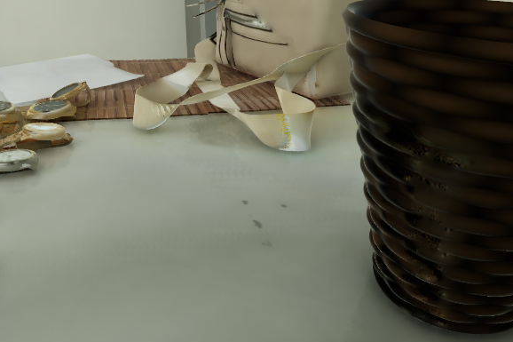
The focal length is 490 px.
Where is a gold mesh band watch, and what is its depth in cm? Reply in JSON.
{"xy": [71, 91], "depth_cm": 61.4}
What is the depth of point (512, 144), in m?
0.22
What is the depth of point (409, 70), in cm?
22.4
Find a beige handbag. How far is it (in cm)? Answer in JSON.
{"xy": [274, 29], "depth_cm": 71.4}
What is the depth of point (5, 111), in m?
0.53
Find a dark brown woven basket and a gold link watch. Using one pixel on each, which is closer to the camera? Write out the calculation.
Dark brown woven basket: at (463, 126), depth ~ 22.1 cm
Gold link watch: at (58, 111), depth ~ 57.5 cm
Depths: 22.1 < 57.5
Closer to the camera: dark brown woven basket
